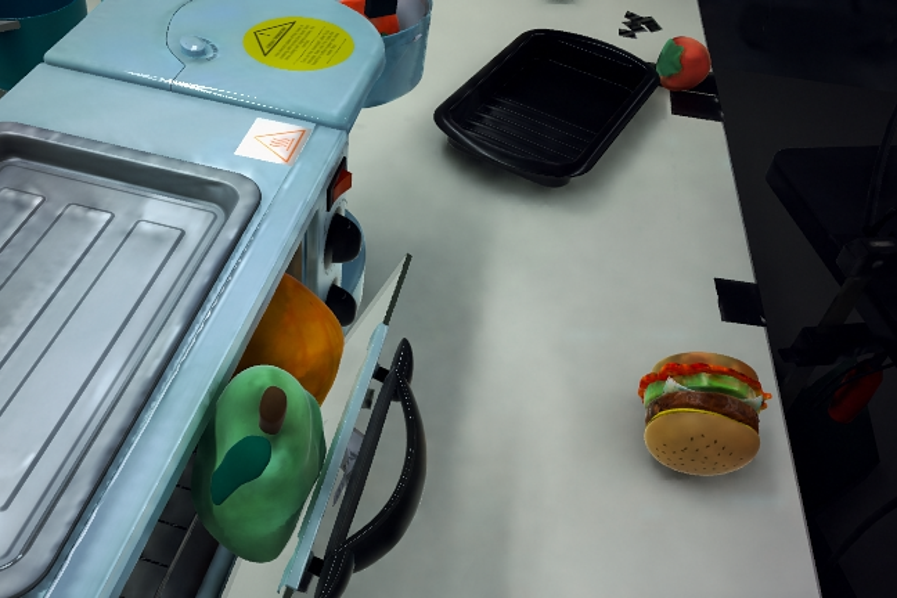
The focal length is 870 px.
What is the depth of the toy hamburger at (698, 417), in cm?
55.4
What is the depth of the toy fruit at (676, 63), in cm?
85.4
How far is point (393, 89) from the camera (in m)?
0.599
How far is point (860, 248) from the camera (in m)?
0.660
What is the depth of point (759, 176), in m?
2.149
